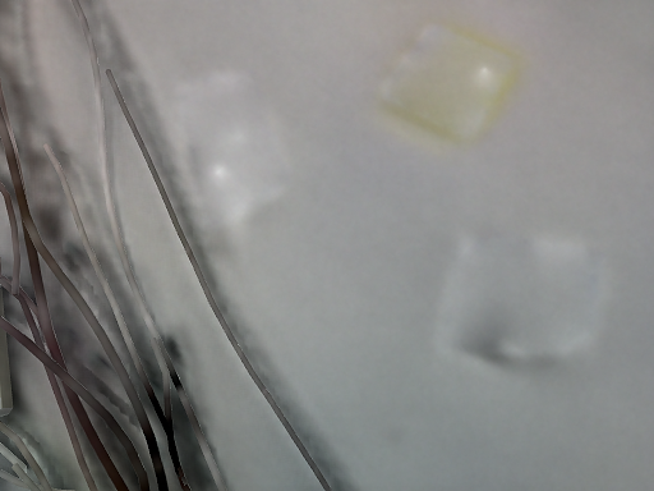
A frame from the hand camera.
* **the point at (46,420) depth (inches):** 5.8
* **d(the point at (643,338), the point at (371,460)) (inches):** 2.5
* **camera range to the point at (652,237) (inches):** 6.0
